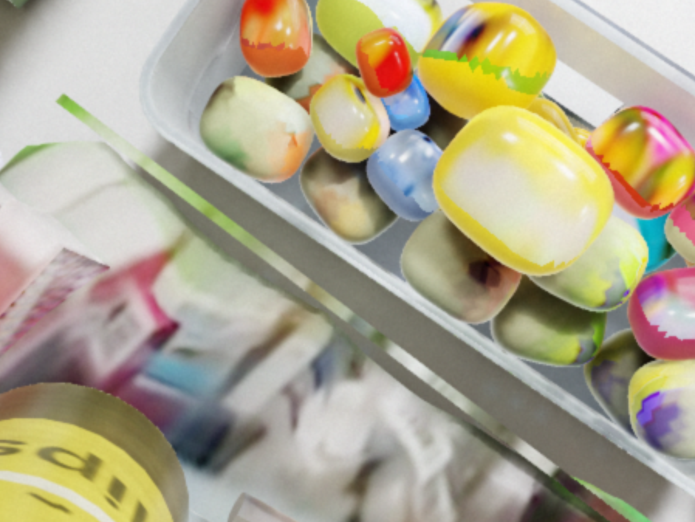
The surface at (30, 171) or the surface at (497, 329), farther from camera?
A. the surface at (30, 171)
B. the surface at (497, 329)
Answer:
B
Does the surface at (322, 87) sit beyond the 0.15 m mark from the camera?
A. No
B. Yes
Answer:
B
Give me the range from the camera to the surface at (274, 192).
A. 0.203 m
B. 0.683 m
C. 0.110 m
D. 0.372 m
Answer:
D
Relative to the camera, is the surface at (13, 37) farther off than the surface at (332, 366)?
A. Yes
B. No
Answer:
A
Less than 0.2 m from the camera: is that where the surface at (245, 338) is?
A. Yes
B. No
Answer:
B
